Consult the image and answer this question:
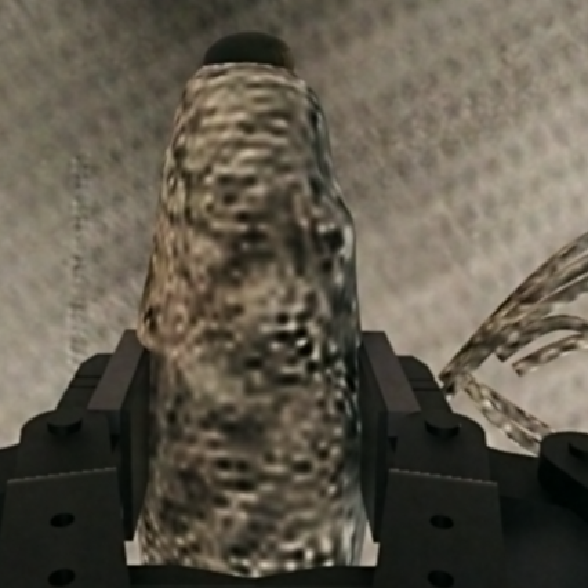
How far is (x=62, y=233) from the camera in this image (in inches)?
9.45

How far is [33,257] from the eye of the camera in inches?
9.52

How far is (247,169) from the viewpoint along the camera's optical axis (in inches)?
4.99

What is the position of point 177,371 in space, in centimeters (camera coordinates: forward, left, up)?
(13.7, 2.0, -1.3)

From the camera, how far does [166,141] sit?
0.764ft

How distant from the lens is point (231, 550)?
136 millimetres

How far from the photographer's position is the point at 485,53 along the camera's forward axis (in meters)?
0.23

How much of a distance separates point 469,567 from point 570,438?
0.04 m

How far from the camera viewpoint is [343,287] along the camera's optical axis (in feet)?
0.45

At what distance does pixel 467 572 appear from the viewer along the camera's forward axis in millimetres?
78

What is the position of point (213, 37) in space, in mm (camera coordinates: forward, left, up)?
(224, 24, 77)

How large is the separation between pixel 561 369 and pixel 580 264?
0.11m

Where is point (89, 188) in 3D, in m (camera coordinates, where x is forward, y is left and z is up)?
(0.236, 0.063, 0.033)

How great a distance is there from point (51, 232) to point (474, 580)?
192mm

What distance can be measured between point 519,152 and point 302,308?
5.42 inches

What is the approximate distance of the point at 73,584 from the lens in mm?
75
